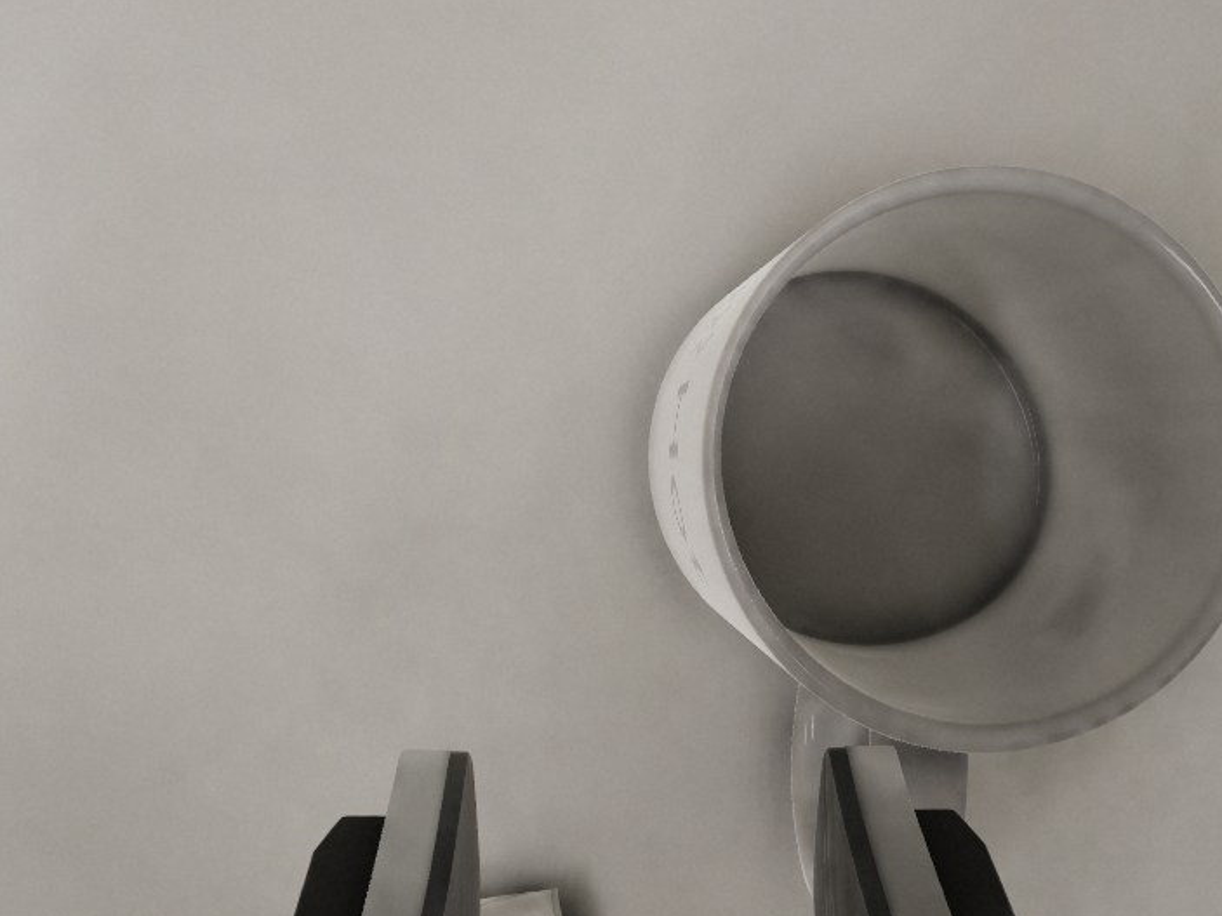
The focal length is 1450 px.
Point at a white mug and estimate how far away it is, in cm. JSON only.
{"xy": [963, 525], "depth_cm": 29.0}
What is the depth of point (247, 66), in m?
0.294
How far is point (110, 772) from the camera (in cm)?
29.7
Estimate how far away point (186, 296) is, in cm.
29.5
